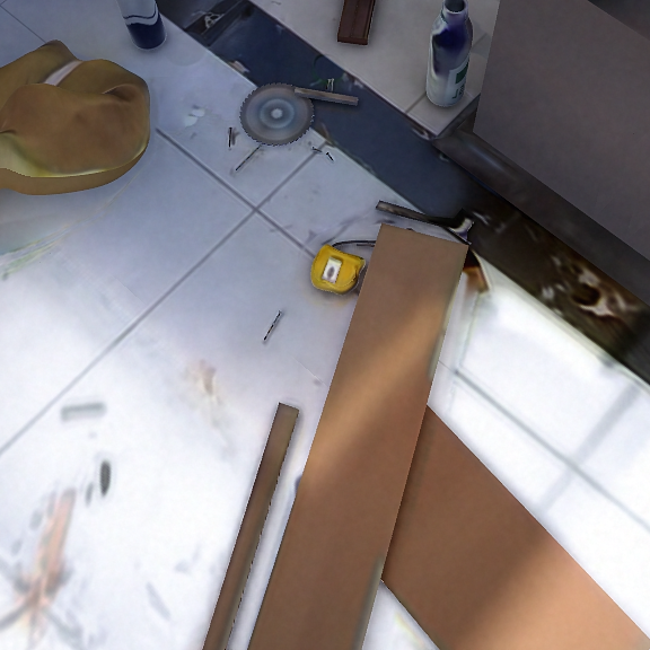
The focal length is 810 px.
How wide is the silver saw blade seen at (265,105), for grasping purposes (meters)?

0.11 meters

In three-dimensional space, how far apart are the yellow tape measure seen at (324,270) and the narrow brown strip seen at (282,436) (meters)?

0.25 meters

